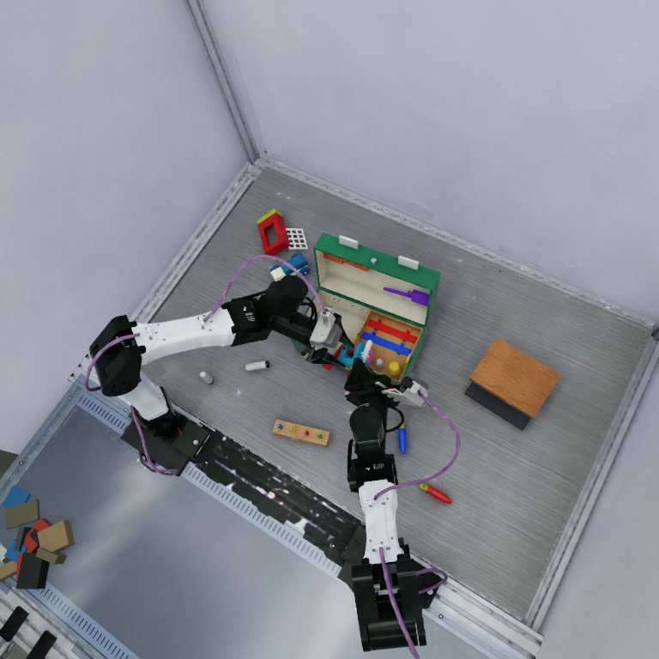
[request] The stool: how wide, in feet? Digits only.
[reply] 0.5
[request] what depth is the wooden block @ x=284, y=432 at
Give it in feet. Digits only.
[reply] 4.3
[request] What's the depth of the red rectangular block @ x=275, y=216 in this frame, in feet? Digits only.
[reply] 4.9
